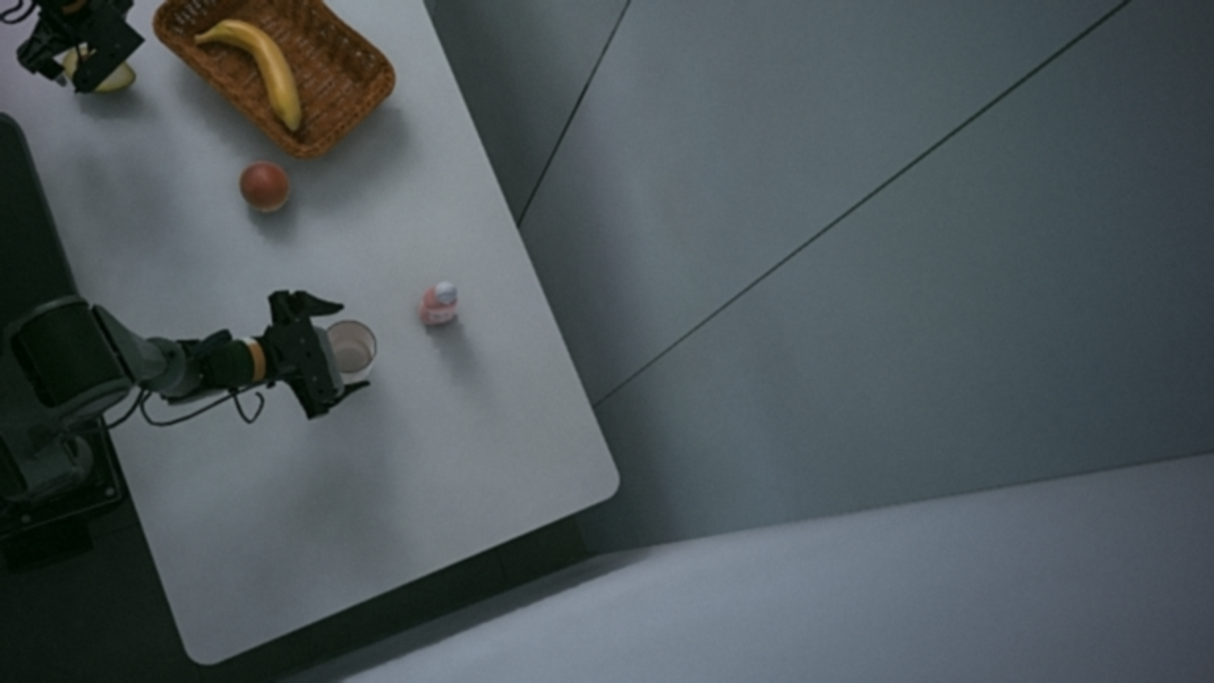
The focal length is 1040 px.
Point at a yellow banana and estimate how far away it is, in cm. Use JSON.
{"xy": [225, 32], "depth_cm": 143.0}
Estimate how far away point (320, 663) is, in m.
1.94
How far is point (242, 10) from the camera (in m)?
1.48
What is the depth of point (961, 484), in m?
0.88
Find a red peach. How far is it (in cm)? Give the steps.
Pixel: (261, 182)
Edges: (239, 186), (289, 186)
Size in pixels = 289 − 239 = 50 px
True size ≈ 6.5 cm
Depth = focal length × true size ÷ size in pixels = 1040 × 6.5 ÷ 50 = 135.2 cm
